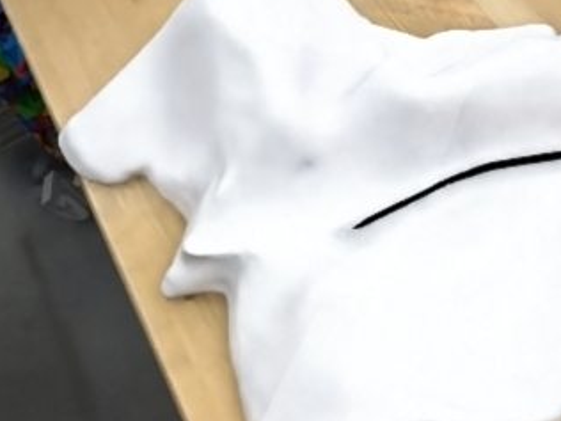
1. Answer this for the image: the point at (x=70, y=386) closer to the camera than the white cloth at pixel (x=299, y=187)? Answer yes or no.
no
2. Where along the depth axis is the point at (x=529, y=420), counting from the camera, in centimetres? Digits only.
35.4
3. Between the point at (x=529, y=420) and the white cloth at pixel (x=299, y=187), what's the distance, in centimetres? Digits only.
18.2
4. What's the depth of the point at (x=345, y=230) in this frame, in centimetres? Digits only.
42.5
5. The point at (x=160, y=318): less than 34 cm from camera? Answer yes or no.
no
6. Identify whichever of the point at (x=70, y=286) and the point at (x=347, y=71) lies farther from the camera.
point at (x=70, y=286)
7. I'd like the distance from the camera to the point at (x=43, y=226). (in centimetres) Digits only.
181.1
